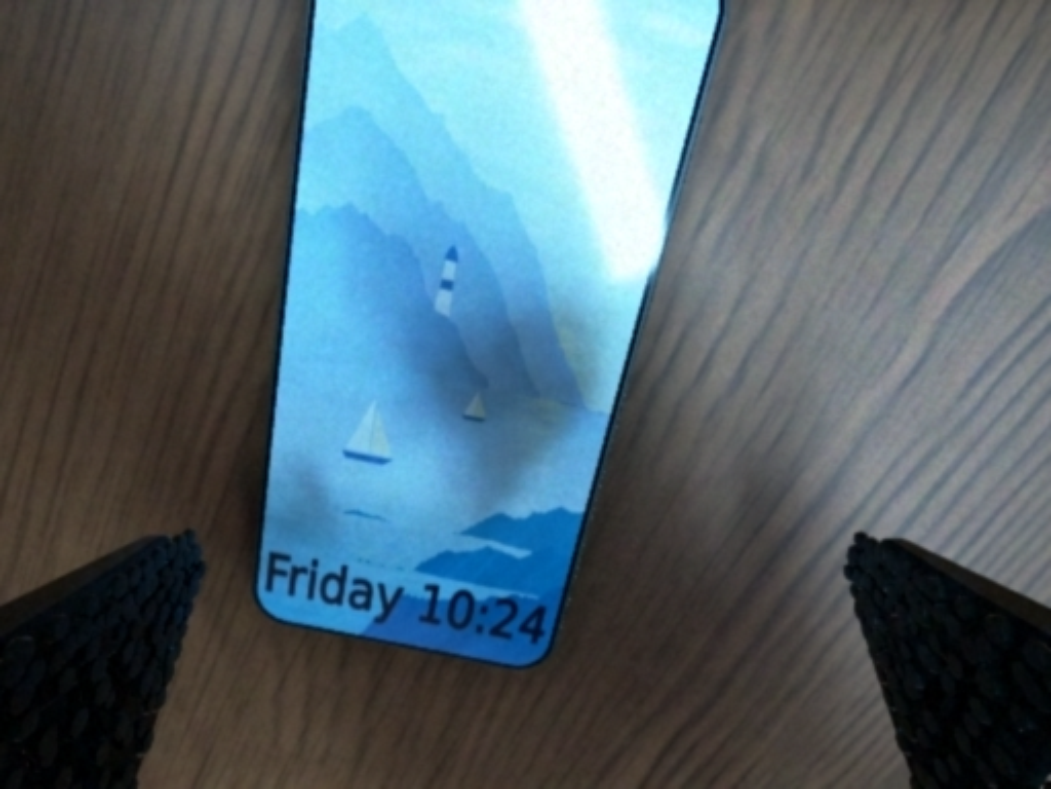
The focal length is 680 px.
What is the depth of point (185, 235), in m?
0.145
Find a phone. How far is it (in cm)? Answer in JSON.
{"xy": [489, 161], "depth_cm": 13.0}
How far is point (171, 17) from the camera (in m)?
0.132
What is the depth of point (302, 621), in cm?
16.5
